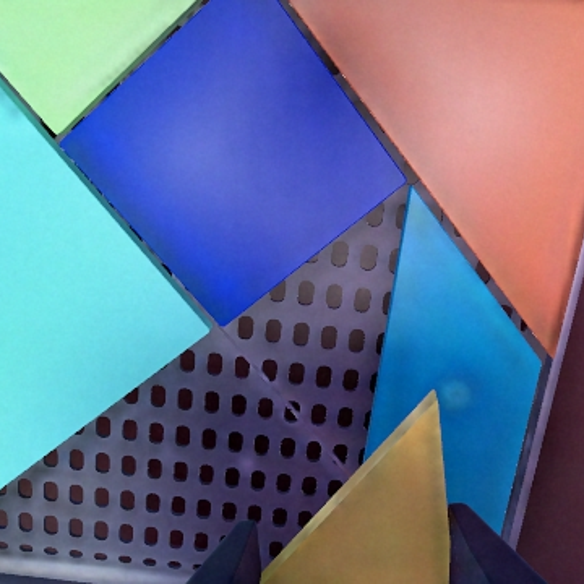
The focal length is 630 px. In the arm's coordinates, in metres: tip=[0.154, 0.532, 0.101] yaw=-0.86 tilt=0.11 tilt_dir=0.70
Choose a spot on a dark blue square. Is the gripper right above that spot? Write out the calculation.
Dark blue square: pixel (210, 135)
Where the gripper would land: (348, 439)
Offset right in the image ≈ -0.023 m
Offset up in the image ≈ 0.068 m
Image right, in the arm's axes = (cos(yaw), sin(yaw)) = (cos(-0.86), sin(-0.86)) = (0.652, -0.758)
Image up, in the arm's axes = (-sin(yaw), cos(yaw)) = (0.758, 0.652)
Move = offset right × image right + offset up × image up = -0.023 × (0.652, -0.758) + 0.068 × (0.758, 0.652) = (0.037, 0.062) m
New position = tip + move = (0.154, 0.532) + (0.037, 0.062) = (0.191, 0.594) m
Length of the move = √(0.037² + 0.062²) = 0.072 m
Lined up (within 0.02 m)? 0.072 ≥ 0.02, so no
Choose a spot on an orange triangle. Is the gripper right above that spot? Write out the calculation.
Orange triangle: pixel (471, 90)
Where the gripper would land: (348, 439)
Offset right in the image ≈ 0.026 m
Offset up in the image ≈ 0.074 m
Image right, in the arm's axes = (cos(yaw), sin(yaw)) = (cos(-0.86), sin(-0.86)) = (0.652, -0.758)
Image up, in the arm's axes = (-sin(yaw), cos(yaw)) = (0.758, 0.652)
Move = offset right × image right + offset up × image up = 0.026 × (0.652, -0.758) + 0.074 × (0.758, 0.652) = (0.073, 0.029) m
New position = tip + move = (0.154, 0.532) + (0.073, 0.029) = (0.227, 0.561) m
Length of the move = √(0.073² + 0.029²) = 0.079 m
Lined up (within 0.02 m)? 0.079 ≥ 0.02, so no
